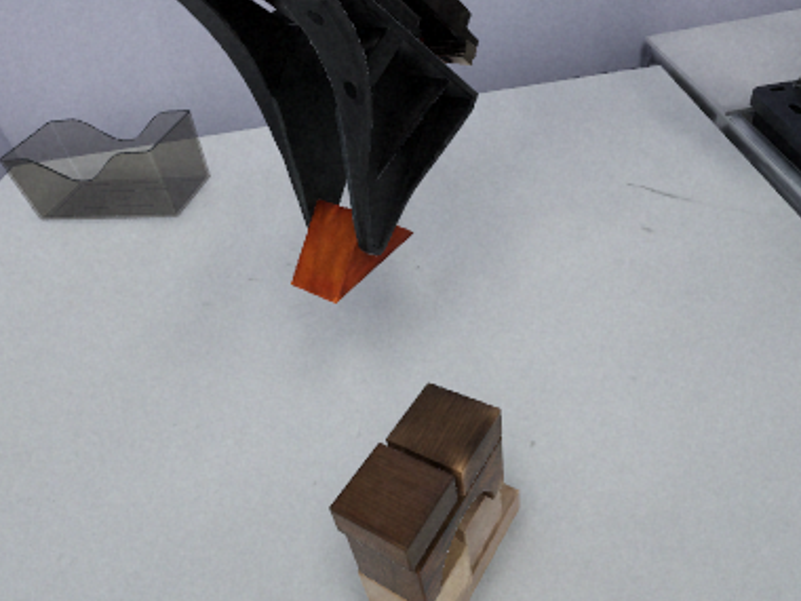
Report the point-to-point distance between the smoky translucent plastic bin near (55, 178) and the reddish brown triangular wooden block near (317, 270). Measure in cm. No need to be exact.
Best guess: 38 cm.
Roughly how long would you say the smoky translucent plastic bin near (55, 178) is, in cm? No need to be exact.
I'd put the smoky translucent plastic bin near (55, 178) at 17 cm.
